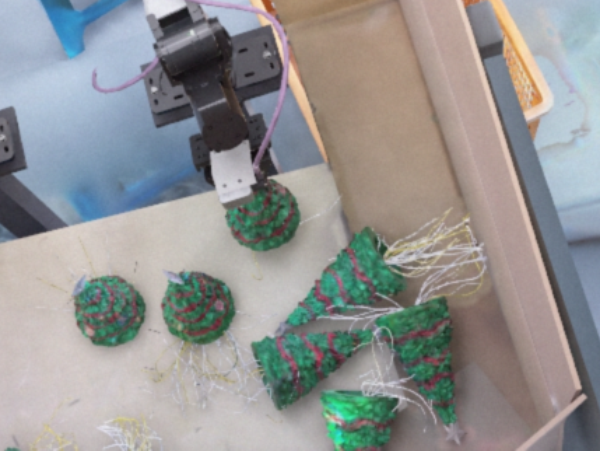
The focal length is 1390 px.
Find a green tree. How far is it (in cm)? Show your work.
Location: (197, 315)
Edges: (167, 326), (230, 292)
Span in pixels = √((230 − 167)² + (326 − 292)²) = 72 px
Actual span ≈ 10.2 cm
Distance = focal length × actual span ÷ span in pixels = 1390 × 10.2 ÷ 72 = 196.9 cm
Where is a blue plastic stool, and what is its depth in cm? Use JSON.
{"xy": [72, 24], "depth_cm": 288.0}
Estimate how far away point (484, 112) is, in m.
1.36
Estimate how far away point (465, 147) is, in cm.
163.7
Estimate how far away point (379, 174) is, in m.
2.00
